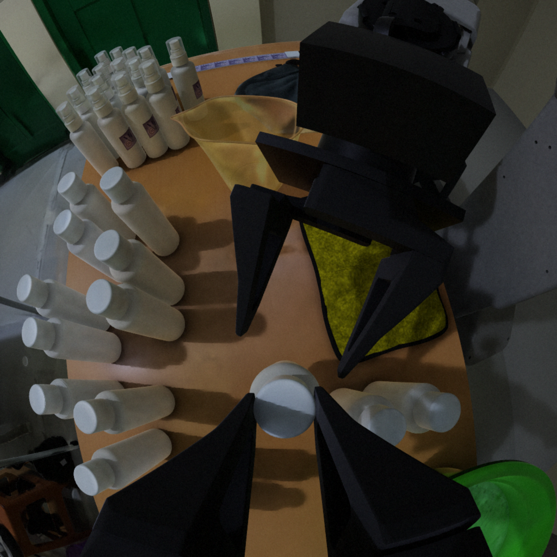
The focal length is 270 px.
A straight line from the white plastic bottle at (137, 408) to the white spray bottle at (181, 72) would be 41.3 cm long.
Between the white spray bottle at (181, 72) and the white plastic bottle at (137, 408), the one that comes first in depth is the white plastic bottle.
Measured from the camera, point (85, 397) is 18.8 cm away.
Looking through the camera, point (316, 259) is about 30.0 cm away.
